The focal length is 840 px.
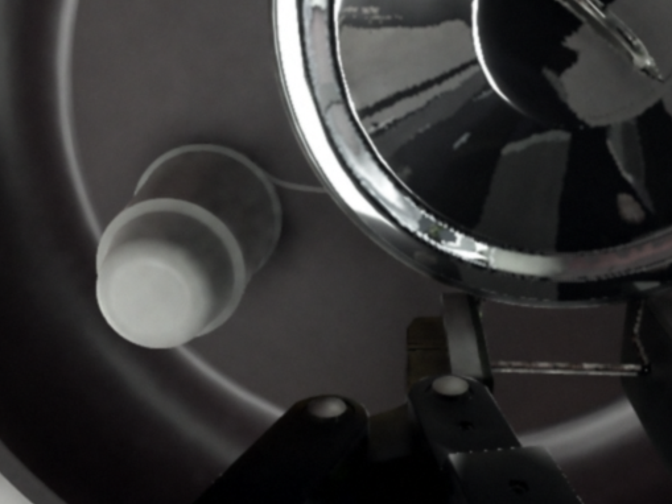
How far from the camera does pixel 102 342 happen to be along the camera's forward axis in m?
0.273

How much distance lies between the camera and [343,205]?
14.4 cm

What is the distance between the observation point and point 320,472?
0.352ft

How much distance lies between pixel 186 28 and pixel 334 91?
12.3 centimetres

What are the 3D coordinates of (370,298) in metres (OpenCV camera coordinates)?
(0.011, 0.015, 0.271)

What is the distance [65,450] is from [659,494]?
18.7 cm

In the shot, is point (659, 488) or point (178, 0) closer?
point (178, 0)

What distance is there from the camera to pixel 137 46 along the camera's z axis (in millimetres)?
250

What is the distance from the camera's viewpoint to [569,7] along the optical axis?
0.131 meters

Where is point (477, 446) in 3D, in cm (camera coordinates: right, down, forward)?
(1.8, 2.5, 11.0)

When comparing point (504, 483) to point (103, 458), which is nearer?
point (504, 483)

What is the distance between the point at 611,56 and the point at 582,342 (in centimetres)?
15.7

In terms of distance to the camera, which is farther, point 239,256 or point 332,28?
point 239,256

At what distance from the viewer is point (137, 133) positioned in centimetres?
25.8

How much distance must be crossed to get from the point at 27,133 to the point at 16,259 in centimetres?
3.8

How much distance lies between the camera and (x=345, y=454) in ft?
0.366

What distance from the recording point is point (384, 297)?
271mm
